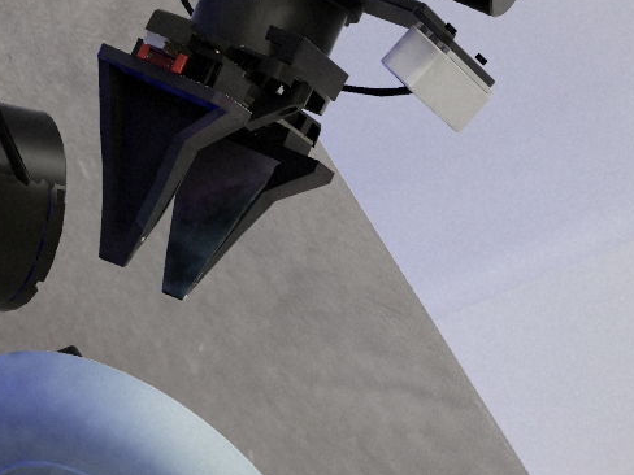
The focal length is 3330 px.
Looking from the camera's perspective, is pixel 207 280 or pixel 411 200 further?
pixel 411 200

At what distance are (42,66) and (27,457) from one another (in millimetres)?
367

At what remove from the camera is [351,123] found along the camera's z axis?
2.694 metres

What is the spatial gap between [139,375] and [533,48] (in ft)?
3.324

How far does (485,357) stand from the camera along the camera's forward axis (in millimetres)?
2640

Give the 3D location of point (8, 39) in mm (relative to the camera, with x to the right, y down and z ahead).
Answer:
(-155, -100, 1674)

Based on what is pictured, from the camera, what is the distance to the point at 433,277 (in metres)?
2.745

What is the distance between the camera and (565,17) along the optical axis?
8.526 feet

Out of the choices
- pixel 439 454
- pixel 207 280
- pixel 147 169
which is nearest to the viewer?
pixel 147 169

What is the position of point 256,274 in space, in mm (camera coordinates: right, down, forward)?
(-33, 20, 1806)

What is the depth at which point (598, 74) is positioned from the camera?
102.99 inches

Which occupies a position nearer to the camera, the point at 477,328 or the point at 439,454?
the point at 439,454

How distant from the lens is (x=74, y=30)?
5.689 ft

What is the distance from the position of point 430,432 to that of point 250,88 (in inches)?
24.59

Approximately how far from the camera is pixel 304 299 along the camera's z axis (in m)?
1.843

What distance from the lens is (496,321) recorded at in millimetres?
2691

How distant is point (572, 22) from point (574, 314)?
0.752ft

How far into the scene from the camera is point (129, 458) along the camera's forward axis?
1337 mm

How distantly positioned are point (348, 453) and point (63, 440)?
1.598 ft

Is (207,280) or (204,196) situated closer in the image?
(204,196)

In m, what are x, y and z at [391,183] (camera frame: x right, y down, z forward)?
(0.061, -0.044, 2.712)

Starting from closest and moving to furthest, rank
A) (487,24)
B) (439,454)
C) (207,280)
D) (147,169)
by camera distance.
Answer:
(147,169), (207,280), (439,454), (487,24)

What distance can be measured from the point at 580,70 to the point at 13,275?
167.3cm
